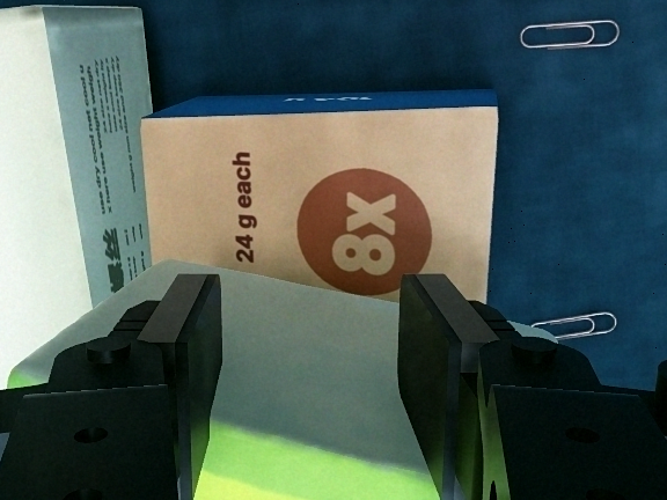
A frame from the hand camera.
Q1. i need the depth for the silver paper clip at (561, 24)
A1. About 9.1 inches

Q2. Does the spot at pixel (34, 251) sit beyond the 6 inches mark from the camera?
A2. Yes

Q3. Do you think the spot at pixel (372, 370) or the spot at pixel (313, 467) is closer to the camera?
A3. The spot at pixel (313, 467)

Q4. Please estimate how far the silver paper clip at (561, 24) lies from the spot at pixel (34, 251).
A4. About 6.6 inches

